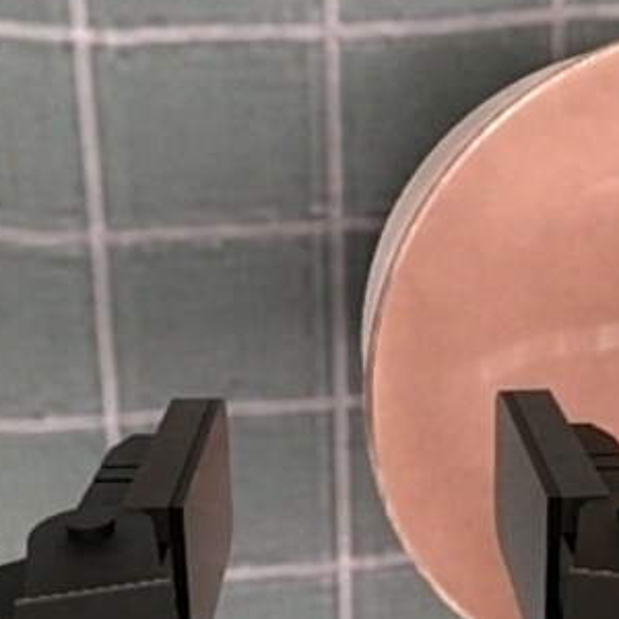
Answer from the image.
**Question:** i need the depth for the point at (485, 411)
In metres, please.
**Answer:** Around 0.237 m

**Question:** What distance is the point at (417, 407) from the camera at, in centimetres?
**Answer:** Around 22.5 cm

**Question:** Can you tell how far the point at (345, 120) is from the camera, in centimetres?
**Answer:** Around 23.0 cm

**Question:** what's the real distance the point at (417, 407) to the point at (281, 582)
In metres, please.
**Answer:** Around 0.058 m

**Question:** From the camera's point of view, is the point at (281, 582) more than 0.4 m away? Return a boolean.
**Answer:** False

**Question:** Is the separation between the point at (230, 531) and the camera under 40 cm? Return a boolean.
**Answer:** True

